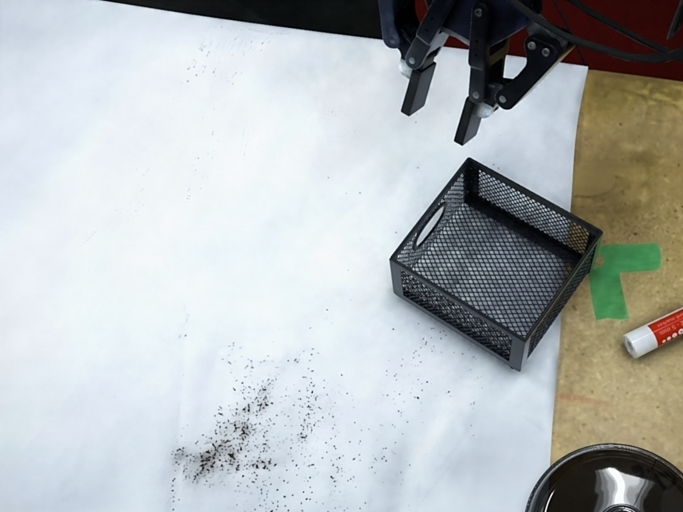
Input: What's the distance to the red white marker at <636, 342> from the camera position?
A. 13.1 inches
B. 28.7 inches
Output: B.
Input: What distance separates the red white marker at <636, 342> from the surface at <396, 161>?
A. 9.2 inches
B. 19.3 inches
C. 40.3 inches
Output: A.
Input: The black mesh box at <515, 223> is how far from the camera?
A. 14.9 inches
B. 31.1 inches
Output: B.
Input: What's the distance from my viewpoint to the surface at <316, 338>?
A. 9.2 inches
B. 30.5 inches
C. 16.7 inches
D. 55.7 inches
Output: B.
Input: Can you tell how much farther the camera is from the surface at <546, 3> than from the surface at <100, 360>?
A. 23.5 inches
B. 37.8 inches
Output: B.
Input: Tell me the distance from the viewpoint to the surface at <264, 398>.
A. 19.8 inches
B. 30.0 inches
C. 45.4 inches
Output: B.
